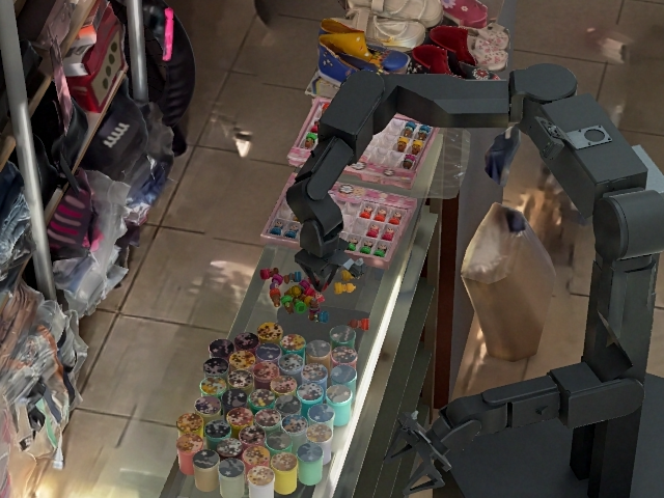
Operator: What's the z-distance of the yellow pot seen at (282, 481) from the camera, in feet? A rough figure will do. Format: JSON
Robot: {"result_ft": 13}
Operator: What distance separates the spot at pixel (359, 487) from the camera, in feet? A rough figure will do. Format: JSON
Robot: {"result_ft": 15}
Operator: Is the beige bag seen at (509, 327) nearer the camera than the spot at pixel (431, 433), or is it the reverse? Format: JSON
Robot: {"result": "spot at pixel (431, 433)"}
Operator: Does the spot at pixel (395, 231) appear closer to the camera than the spot at pixel (487, 341) in this picture? Format: JSON
Robot: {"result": true}
Operator: So how far away from us is the spot at pixel (485, 90) in this picture, in feet? A rough figure will do. Format: JSON
Robot: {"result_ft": 14}
